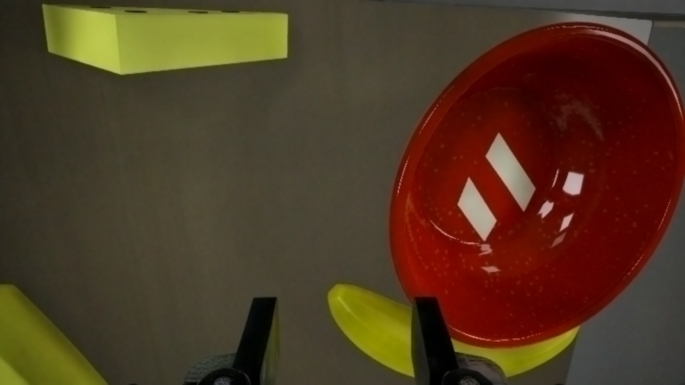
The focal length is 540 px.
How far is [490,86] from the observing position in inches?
10.91

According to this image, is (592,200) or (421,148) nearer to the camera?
(421,148)

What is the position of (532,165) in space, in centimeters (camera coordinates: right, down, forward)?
(10.7, -1.5, 30.5)

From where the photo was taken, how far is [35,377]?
0.722ft

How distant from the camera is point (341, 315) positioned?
27.7 cm

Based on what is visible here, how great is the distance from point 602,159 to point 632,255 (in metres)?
0.05

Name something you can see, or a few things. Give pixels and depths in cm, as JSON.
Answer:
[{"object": "red bowl", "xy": [573, 168], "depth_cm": 30.6}, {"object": "yellow block", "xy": [119, 50], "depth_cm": 16.7}]

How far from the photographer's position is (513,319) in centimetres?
28.4

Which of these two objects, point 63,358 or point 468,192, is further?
point 468,192

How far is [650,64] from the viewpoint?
0.24m

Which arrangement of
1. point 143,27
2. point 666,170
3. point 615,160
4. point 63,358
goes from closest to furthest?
1. point 143,27
2. point 63,358
3. point 666,170
4. point 615,160

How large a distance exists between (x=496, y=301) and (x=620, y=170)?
3.83 inches

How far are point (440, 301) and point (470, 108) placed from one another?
100 millimetres

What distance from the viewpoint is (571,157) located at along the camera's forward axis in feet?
1.00

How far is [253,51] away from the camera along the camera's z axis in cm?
21.7

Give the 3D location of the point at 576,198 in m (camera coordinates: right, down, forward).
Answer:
(0.133, 0.003, 0.309)

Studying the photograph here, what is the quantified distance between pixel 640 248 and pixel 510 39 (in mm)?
143

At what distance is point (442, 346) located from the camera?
0.463ft
